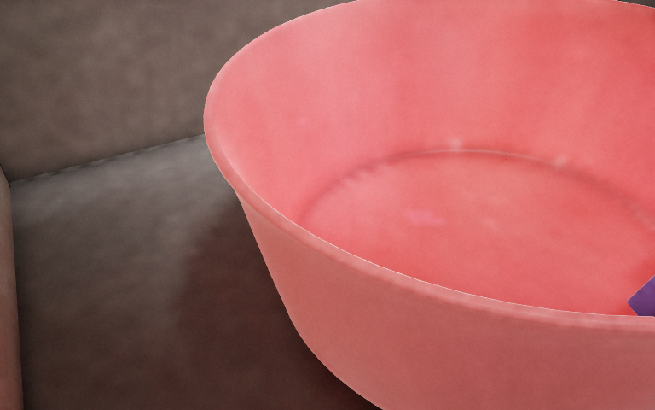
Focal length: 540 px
Operator: Where along the depth axis is the spot at pixel (648, 327), counting from the camera?
A. 0.056 m
B. 0.197 m
C. 0.370 m
D. 0.105 m
Robot: A. 0.056 m
Operator: How far away from the viewer does the spot at pixel (429, 43) sit?
A. 0.151 m
B. 0.265 m
Robot: A. 0.151 m
Operator: Tell me how far into the scene the spot at pixel (194, 253) sits, measured from the camera.
A. 0.158 m
B. 0.088 m
C. 0.049 m
Robot: A. 0.158 m
Operator: Depth to the spot at pixel (558, 278), please.
A. 0.123 m
B. 0.067 m
Robot: A. 0.123 m
Operator: Give the depth of the spot at pixel (332, 293) relative to the camera.
A. 0.048 m
B. 0.195 m
C. 0.076 m
D. 0.122 m
Robot: C. 0.076 m
Operator: From the camera, how far is the spot at pixel (501, 30)?
A. 0.276 m
B. 0.149 m
C. 0.509 m
Robot: B. 0.149 m
Operator: Give me the range from the camera to the spot at pixel (8, 94).
A. 0.170 m
B. 0.115 m
Robot: A. 0.170 m
Operator: Give an estimate of the distance between the spot at pixel (648, 327) and the spot at pixel (429, 43).
A. 0.067 m
B. 0.112 m
C. 0.040 m
Robot: B. 0.112 m
